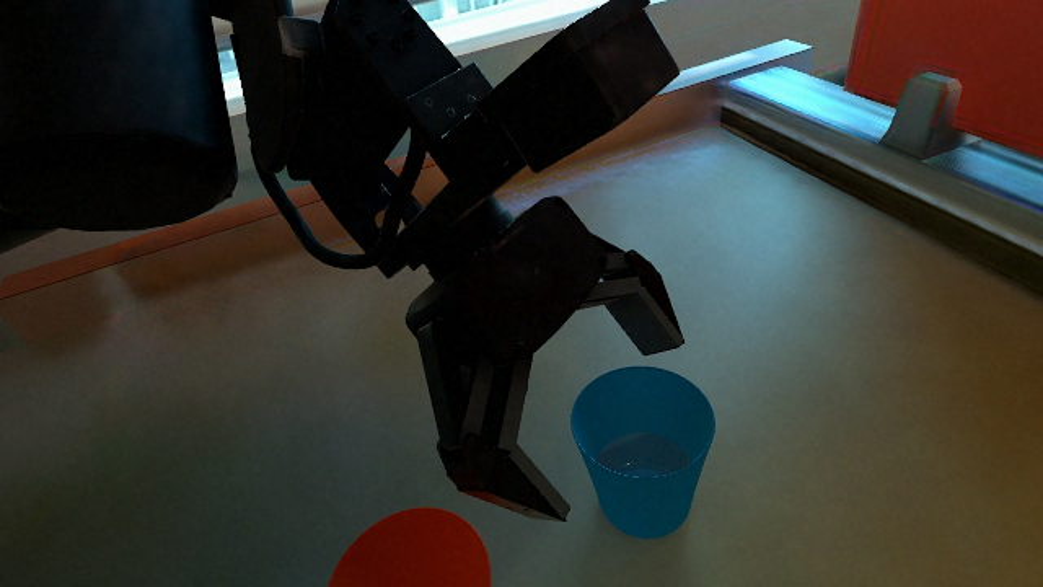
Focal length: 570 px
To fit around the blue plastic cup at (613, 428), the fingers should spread 7.5 cm.
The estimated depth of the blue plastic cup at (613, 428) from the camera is 37.1 cm.
